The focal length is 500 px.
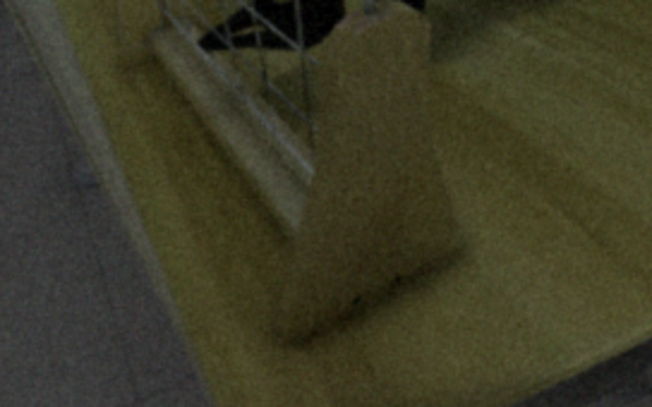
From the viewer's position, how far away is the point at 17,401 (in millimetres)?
1003

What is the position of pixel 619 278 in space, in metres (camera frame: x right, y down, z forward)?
(0.148, 0.039, 0.355)

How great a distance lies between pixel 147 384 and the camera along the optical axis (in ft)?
3.41

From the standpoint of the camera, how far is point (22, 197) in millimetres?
1369

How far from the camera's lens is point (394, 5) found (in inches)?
7.59

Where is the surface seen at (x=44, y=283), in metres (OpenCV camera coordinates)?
(-0.742, 0.218, 1.184)

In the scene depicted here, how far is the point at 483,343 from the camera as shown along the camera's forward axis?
1.082 ft

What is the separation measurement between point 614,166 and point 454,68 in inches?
5.39

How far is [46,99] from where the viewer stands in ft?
5.47

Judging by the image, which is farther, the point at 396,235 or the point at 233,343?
the point at 233,343

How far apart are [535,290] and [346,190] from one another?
0.16 m

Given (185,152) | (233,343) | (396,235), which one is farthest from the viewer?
(185,152)

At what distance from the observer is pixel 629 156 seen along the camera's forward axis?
1.344 ft

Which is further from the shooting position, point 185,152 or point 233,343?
point 185,152

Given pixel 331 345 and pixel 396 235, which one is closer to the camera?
pixel 396 235

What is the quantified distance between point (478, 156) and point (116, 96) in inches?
13.16

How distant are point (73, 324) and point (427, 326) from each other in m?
1.05

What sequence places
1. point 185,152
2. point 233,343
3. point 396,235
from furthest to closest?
point 185,152, point 233,343, point 396,235

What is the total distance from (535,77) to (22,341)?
1172 millimetres

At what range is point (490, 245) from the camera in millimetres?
369

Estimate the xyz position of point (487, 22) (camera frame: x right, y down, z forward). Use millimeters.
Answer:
(129, -165, 512)

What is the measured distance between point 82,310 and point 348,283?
105.2cm

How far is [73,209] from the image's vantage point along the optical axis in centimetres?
133.5
